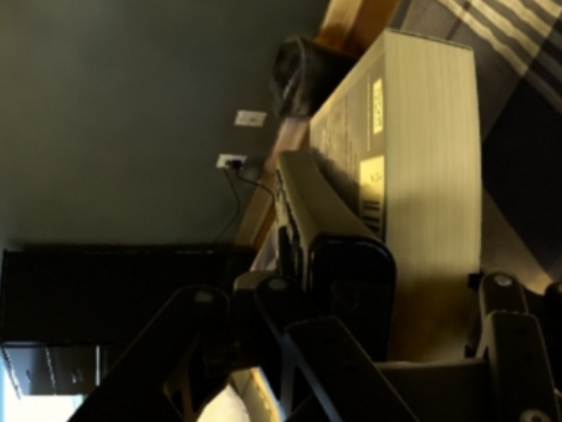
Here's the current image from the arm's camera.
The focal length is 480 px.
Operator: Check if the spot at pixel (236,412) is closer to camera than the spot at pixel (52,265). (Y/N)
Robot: Y
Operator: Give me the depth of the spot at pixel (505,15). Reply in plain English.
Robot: The estimated depth of the spot at pixel (505,15) from the camera is 0.23 m.
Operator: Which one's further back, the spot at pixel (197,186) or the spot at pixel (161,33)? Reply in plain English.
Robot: For the spot at pixel (197,186) versus the spot at pixel (161,33), the deeper object is the spot at pixel (197,186).
